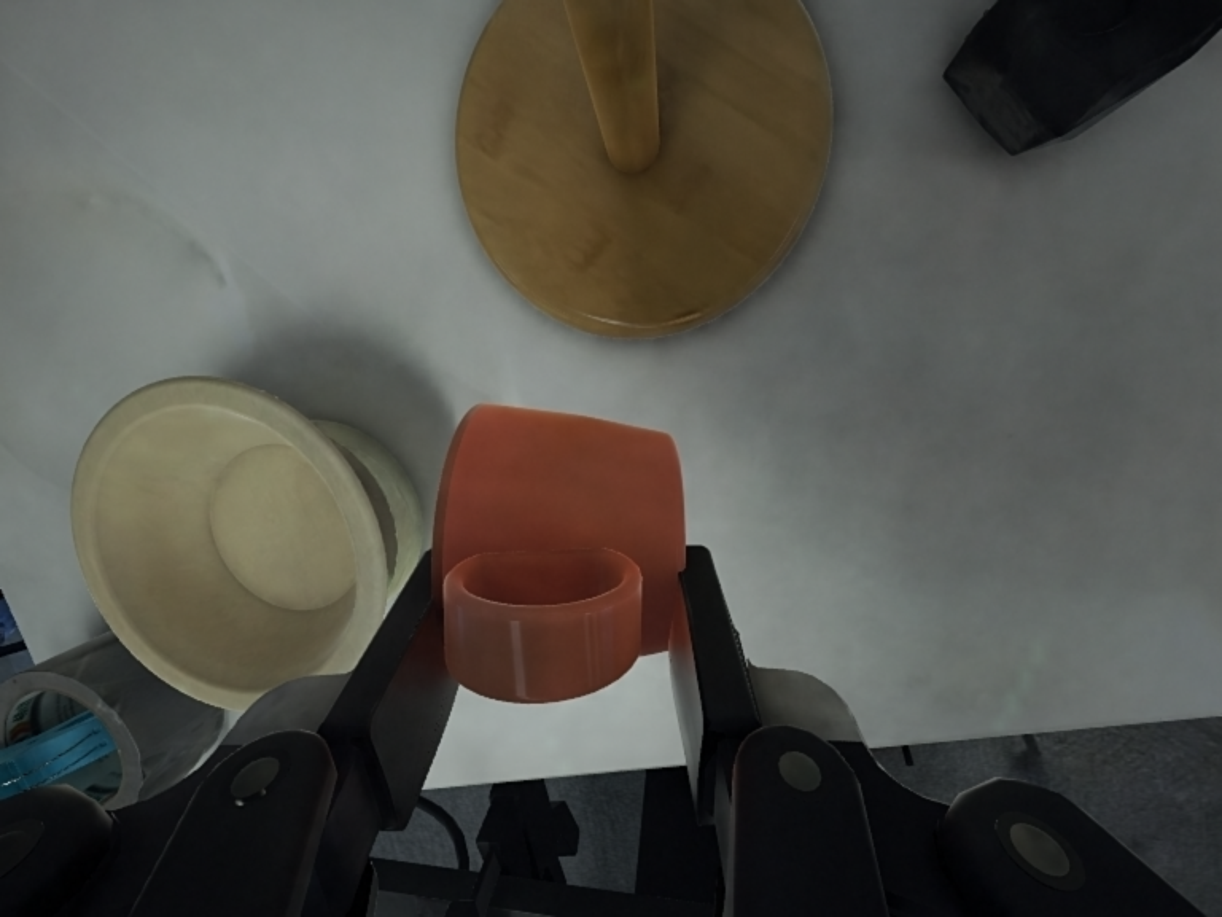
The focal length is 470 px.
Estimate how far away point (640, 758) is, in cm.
27.1
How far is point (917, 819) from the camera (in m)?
0.05
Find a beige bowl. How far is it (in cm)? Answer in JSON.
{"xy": [236, 589], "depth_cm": 25.3}
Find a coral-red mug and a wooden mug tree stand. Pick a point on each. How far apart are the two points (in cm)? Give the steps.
Coral-red mug: pixel (605, 545), depth ~ 7.6 cm
Wooden mug tree stand: pixel (651, 171), depth ~ 20.2 cm
Difference in the image plane ~ 13.9 cm
Depth difference = 20.2 - 7.6 = 12.6 cm
Straight-line distance = sqrt(difference in the image plane**2 + depth difference**2) = sqrt(13.9**2 + 12.6**2) = 18.8 cm
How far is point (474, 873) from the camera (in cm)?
30.9
